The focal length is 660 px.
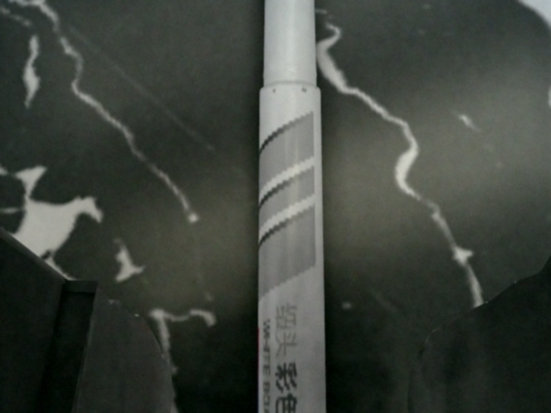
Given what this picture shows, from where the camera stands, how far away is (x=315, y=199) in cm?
10.2

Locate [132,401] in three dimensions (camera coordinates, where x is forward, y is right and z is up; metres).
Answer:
(0.067, -0.014, -0.020)

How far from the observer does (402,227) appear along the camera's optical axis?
11.0 cm

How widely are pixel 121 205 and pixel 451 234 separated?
2.16 inches

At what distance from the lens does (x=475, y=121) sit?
0.368 ft

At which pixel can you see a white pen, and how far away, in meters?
(300, 197), 0.100 meters

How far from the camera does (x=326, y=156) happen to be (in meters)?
0.111

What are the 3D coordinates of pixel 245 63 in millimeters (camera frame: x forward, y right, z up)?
(113, -5, 24)

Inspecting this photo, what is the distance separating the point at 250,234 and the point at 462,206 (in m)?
0.035

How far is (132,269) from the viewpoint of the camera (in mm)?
108

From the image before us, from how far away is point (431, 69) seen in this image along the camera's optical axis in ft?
0.372

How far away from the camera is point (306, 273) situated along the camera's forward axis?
0.099 meters

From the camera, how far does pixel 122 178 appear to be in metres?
0.110

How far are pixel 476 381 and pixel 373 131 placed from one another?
0.181ft

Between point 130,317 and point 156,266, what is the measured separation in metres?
0.044
